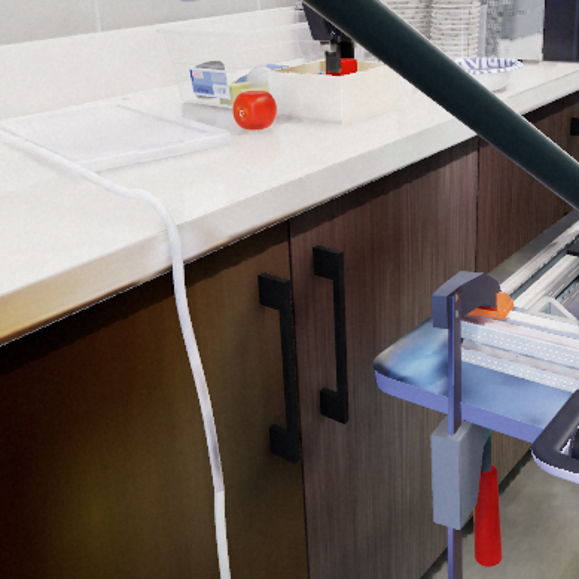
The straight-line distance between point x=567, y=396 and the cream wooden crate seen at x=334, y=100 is 58.1cm.
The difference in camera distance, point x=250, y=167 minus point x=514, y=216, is -44.9cm.
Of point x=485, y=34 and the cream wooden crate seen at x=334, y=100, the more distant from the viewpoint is point x=485, y=34.
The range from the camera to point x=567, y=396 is 56.5cm.
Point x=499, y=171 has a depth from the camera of 122.4cm.
